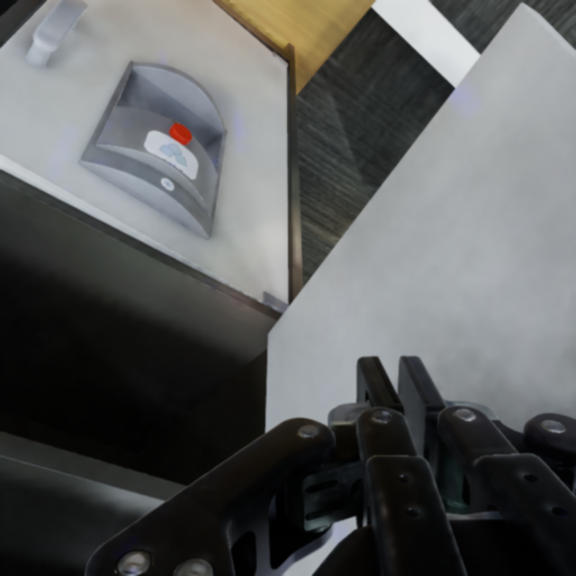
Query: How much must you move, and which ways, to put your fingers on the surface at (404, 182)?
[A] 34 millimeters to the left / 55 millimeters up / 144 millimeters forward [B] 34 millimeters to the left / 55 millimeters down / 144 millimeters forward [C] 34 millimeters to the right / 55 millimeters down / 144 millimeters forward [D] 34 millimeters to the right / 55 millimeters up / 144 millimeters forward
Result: [D] 34 millimeters to the right / 55 millimeters up / 144 millimeters forward
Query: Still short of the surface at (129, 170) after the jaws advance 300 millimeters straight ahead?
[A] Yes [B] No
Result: [B] No
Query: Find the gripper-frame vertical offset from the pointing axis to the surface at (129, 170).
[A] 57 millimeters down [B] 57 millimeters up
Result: [B] 57 millimeters up
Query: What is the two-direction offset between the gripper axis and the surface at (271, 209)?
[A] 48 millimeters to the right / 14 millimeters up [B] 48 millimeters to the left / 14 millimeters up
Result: [B] 48 millimeters to the left / 14 millimeters up
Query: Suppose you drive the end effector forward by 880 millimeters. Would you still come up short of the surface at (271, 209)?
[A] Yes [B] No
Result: [B] No
